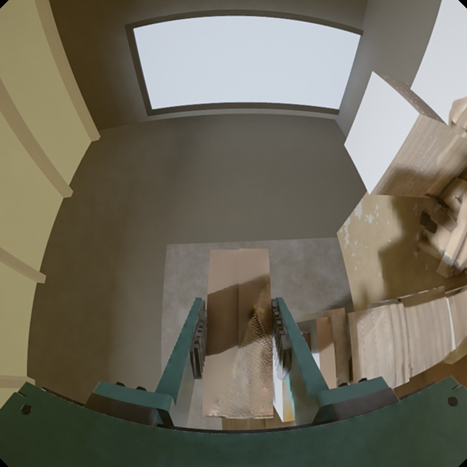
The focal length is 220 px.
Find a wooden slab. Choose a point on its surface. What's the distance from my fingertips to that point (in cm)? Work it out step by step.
Where the fingertips would meet: at (238, 315), depth ≈ 13.1 cm
Wooden slab: at (224, 337), depth ≈ 11.6 cm
Ahead = object depth − fingertip depth = 11.6 − 13.1 = -1.5 cm
Right of the fingertips ≈ -0.9 cm
Down from the fingertips ≈ 0.8 cm
Total distance = √(ahead² + right² + down²) = √((-1.5)² + (-0.9)² + 0.8²) = 1.9 cm
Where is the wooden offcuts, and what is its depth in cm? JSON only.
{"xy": [457, 242], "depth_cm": 29.1}
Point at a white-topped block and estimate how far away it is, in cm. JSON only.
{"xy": [397, 126], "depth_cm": 25.8}
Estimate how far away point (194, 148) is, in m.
1.833
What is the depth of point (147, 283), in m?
1.259
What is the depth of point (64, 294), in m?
1.192
